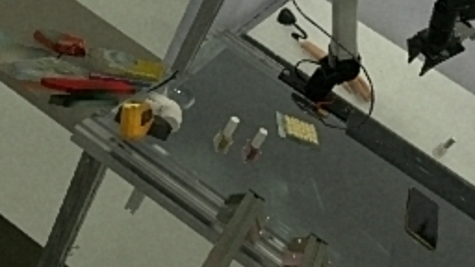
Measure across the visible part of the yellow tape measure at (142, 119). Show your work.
True size ≈ 8.7 cm
Endpoints: (113, 118), (166, 121)
Apparent size = √((166 - 113)² + (121 - 118)²) = 53 px
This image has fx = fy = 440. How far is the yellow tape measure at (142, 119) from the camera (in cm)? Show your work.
Distance from the camera = focal length · true size / apparent size = 440 · 8.7 / 53 = 72.2 cm
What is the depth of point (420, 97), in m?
1.447
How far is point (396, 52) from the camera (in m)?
1.698
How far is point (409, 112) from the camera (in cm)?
131.1
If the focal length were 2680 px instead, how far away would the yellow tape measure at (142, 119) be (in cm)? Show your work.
Distance from the camera = focal length · true size / apparent size = 2680 · 8.7 / 53 = 439.9 cm
